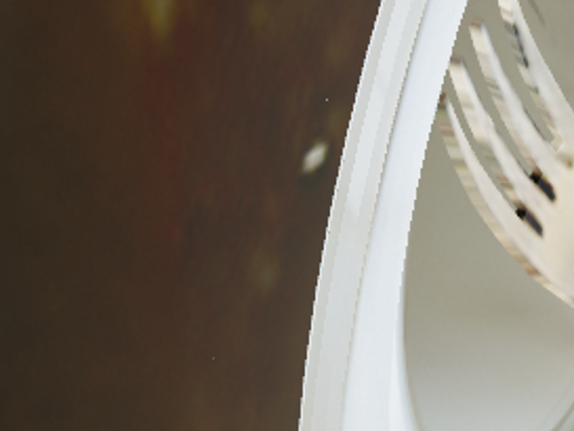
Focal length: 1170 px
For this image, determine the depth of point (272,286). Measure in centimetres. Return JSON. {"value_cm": 13.4}
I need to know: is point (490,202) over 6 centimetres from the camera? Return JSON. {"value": true}
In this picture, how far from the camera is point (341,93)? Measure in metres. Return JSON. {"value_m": 0.135}
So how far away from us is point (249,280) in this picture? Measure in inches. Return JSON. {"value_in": 5.1}
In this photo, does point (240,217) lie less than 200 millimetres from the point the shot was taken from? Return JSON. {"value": true}
